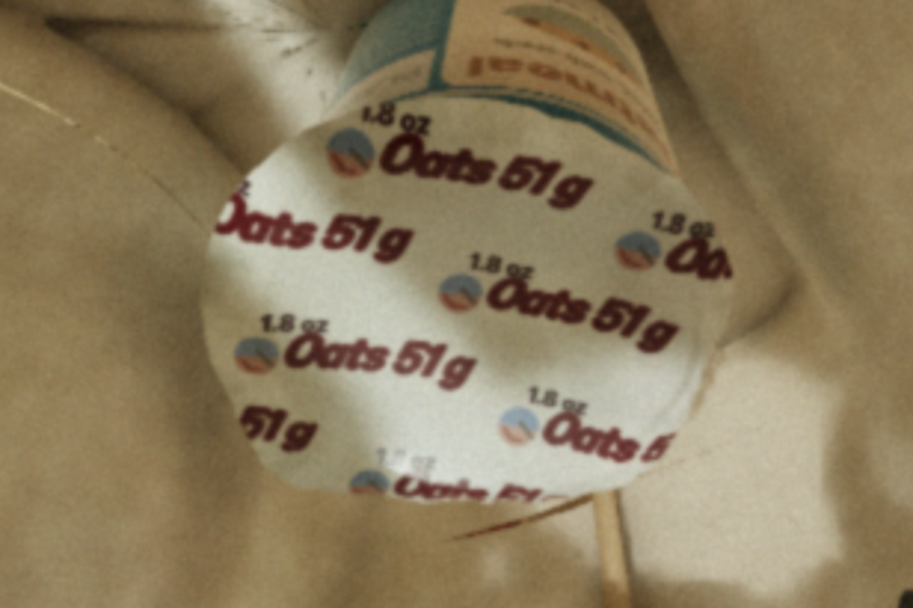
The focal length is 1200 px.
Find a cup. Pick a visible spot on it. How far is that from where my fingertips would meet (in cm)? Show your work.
Where the fingertips would meet: at (443, 556), depth ~ 12.1 cm
Cup: at (455, 170), depth ~ 20.1 cm
Ahead = object depth - fingertip depth = 20.1 - 12.1 = 8.0 cm
Right of the fingertips ~ -0.6 cm
Down from the fingertips ~ -3.8 cm
Distance = sqrt(ahead**2 + right**2 + down**2) = sqrt(8.0**2 + (-0.6)**2 + (-3.8)**2) = 8.9 cm
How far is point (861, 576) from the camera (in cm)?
26.1
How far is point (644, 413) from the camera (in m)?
0.233
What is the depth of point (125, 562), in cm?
20.7
